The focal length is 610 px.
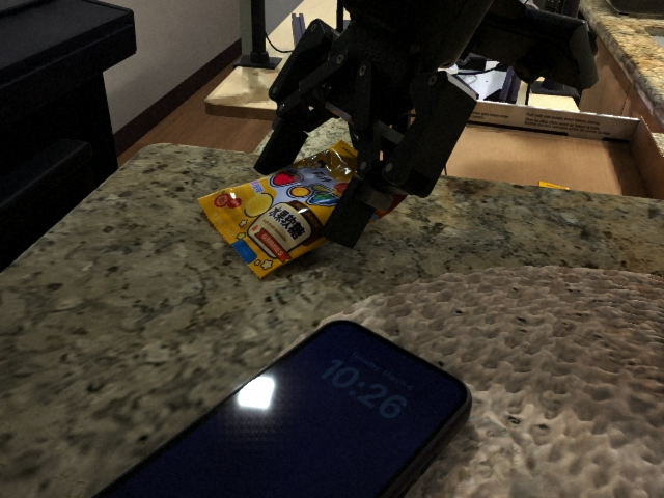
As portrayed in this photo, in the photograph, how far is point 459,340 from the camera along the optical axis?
284 mm

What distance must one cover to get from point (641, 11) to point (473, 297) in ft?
4.931

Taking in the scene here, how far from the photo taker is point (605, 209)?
40.9cm

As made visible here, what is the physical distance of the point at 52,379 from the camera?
0.261 meters

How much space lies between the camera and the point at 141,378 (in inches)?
10.37

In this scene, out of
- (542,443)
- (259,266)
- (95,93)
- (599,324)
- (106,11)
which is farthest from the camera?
(95,93)

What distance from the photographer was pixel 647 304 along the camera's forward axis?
31.3 cm

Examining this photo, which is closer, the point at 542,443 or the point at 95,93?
the point at 542,443

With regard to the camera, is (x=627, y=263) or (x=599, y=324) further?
(x=627, y=263)

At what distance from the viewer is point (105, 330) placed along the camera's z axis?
0.947ft

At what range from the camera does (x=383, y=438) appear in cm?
21.9

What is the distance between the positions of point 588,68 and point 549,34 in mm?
32

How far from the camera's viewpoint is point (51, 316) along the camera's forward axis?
0.295m

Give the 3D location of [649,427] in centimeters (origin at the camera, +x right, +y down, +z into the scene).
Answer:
(12.6, 7.1, 24.3)

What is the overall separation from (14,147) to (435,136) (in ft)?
5.081

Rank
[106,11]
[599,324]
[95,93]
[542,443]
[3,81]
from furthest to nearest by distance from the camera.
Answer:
1. [95,93]
2. [106,11]
3. [3,81]
4. [599,324]
5. [542,443]

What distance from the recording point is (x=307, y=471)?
0.206 m

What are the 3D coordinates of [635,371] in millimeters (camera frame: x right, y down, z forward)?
(134, 54, 271)

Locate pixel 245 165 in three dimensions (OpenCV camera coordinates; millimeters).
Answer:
(-63, -61, 446)

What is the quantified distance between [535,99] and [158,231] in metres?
1.026

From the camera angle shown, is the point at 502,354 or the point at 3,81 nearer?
the point at 502,354

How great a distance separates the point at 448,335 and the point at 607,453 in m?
0.083

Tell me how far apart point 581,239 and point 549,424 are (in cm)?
16.6
